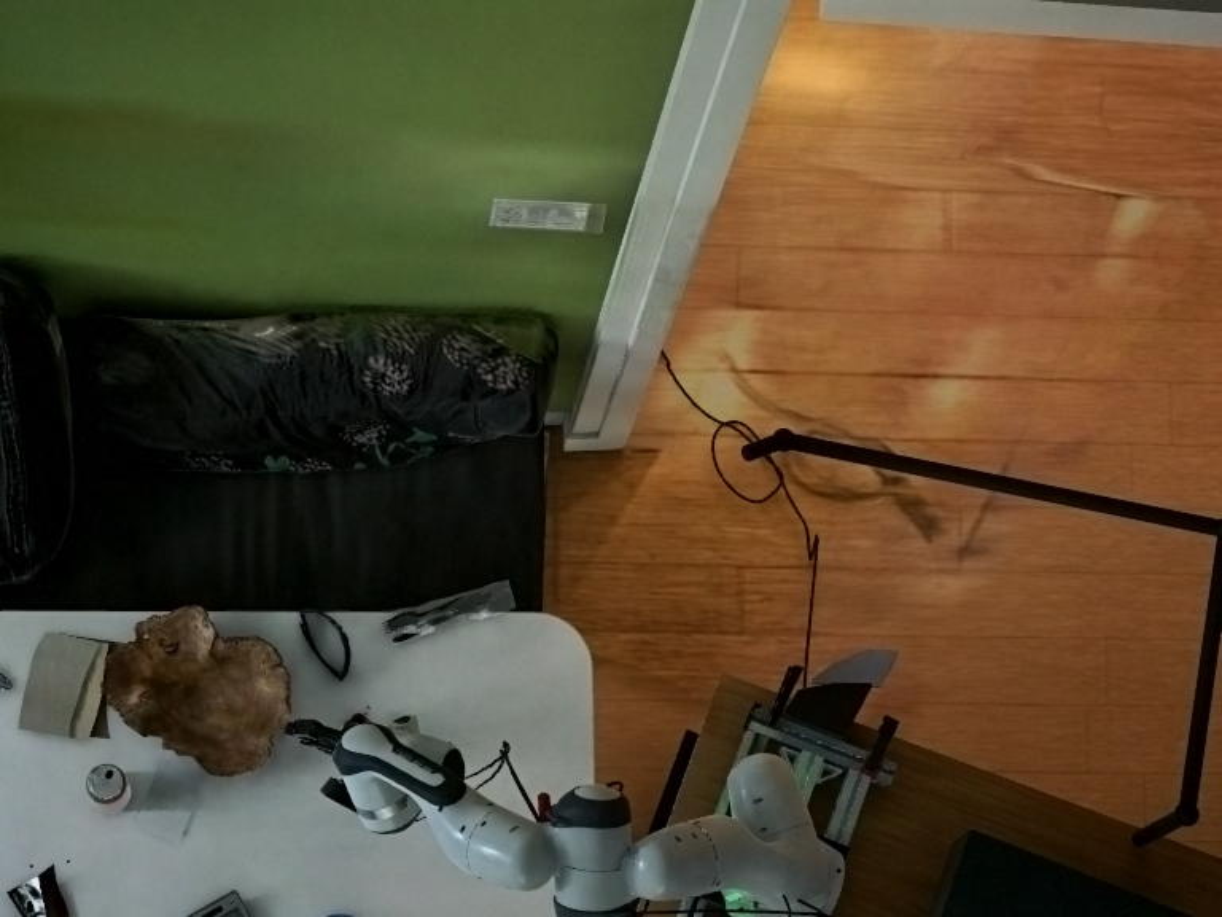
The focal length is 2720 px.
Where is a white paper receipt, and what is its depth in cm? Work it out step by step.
Position in the image: (175, 807)
Edge pixels: (149, 786), (193, 804)
Span in pixels = sqrt((193 - 149)^2 + (804 - 786)^2) = 48 px
Physical span: about 7.8 cm
Depth = focal length * physical span / span in pixels = 2720 * 7.8 / 48 = 442.0 cm
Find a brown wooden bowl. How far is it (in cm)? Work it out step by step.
Position in the image: (241, 701)
Edge pixels: (125, 645), (281, 731)
Span in pixels = sqrt((281 - 125)^2 + (731 - 645)^2) = 178 px
Physical span: about 29.4 cm
Depth = focal length * physical span / span in pixels = 2720 * 29.4 / 178 = 449.3 cm
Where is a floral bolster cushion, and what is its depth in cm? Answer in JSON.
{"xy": [132, 416], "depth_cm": 472.6}
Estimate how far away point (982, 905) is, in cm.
439.7
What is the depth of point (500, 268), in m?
4.596
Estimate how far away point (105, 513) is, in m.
4.822
